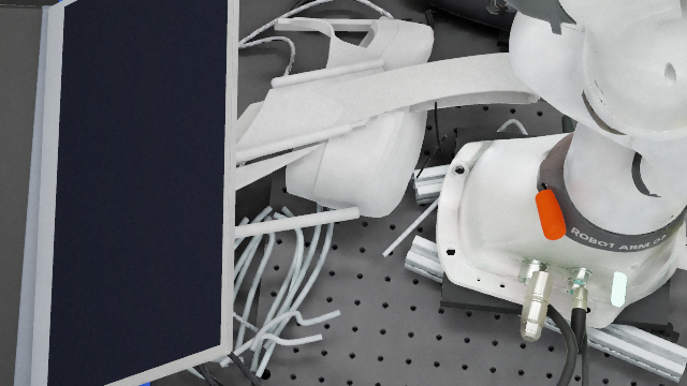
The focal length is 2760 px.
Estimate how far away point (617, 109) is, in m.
1.952
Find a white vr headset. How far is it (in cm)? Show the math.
Position in the image: (360, 114)
Edge pixels: (386, 17), (388, 214)
Span in the image = √((388 − 386)² + (214 − 17)²) = 197 px
Actual span ≈ 18.3 cm
Depth = focal length × actual span / span in the image = 2760 × 18.3 / 197 = 256.4 cm
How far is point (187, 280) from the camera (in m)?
2.205
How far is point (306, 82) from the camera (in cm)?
246.9
